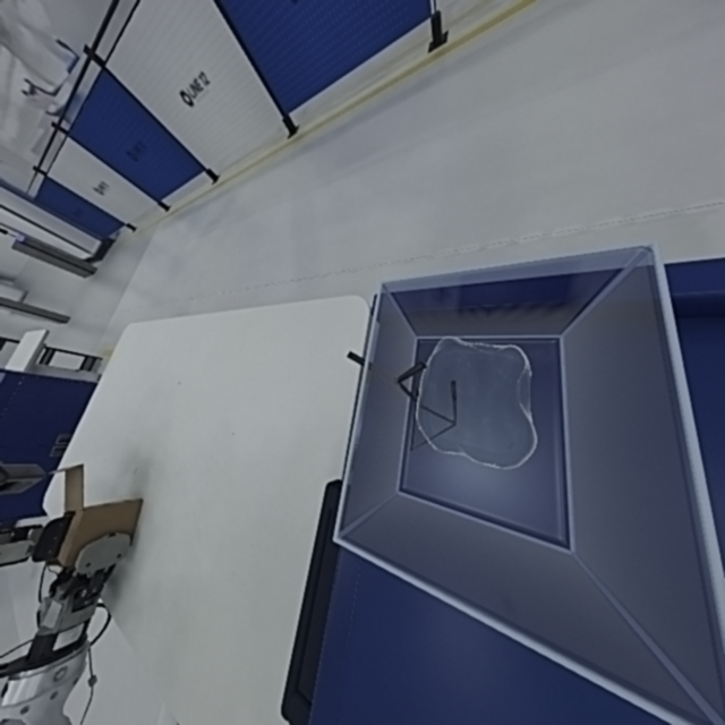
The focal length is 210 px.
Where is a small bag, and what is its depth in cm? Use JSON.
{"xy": [495, 438], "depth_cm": 7.8}
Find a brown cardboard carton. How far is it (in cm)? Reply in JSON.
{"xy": [91, 528], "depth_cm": 36.2}
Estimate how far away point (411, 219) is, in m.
1.266
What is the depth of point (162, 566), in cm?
35.2
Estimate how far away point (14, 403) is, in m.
0.950
